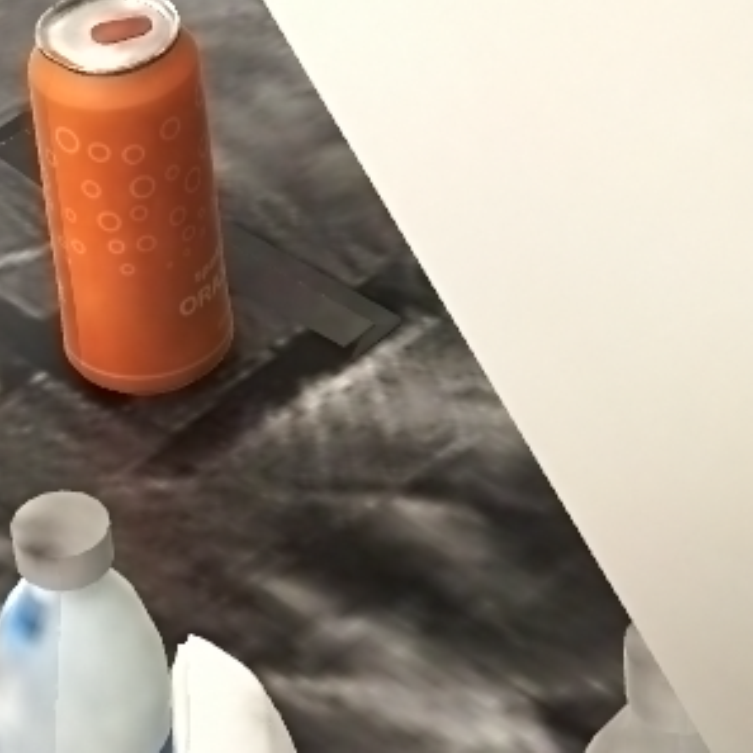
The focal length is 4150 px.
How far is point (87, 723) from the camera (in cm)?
125.7
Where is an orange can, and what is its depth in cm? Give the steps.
Location: (140, 237)
Edges: (46, 200), (215, 179)
Size in pixels = √((215 − 46)² + (200 − 179)²) = 170 px
Physical size ≈ 6.4 cm
Depth = focal length × physical size / size in pixels = 4150 × 6.4 / 170 = 156.2 cm
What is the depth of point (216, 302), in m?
1.60
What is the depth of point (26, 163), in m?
1.75
